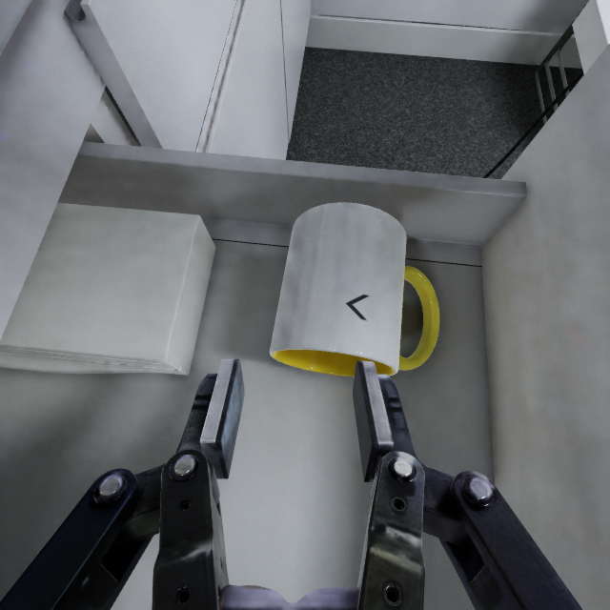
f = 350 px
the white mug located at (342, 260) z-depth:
20.1 centimetres
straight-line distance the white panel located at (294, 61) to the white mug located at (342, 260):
101.3 centimetres
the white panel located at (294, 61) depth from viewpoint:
97.1 centimetres
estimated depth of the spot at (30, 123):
18.5 centimetres
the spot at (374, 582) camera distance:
7.1 centimetres
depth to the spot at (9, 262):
18.1 centimetres
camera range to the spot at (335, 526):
22.8 centimetres
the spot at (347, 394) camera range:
25.6 centimetres
